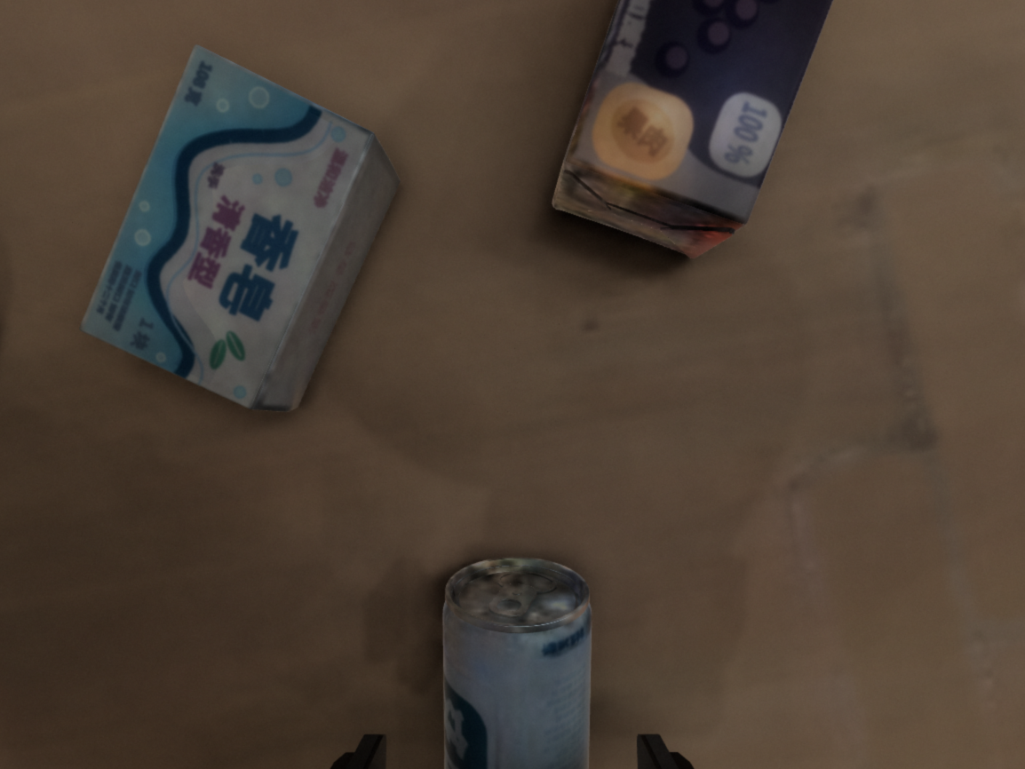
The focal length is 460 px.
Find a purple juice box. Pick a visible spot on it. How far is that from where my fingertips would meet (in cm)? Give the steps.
Where the fingertips would meet: at (511, 751), depth ~ 16.0 cm
Purple juice box: at (706, 112), depth ~ 13.3 cm
Forward = object depth - fingertip depth = 13.3 - 16.0 = -2.7 cm
Right of the fingertips ~ 5.7 cm
Down from the fingertips ~ -20.7 cm
Straight-line distance = sqrt(forward**2 + right**2 + down**2) = sqrt((-2.7)**2 + 5.7**2 + (-20.7)**2) = 21.6 cm
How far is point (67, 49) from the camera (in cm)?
17.0
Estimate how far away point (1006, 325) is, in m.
0.179
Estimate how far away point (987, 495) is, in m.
0.185
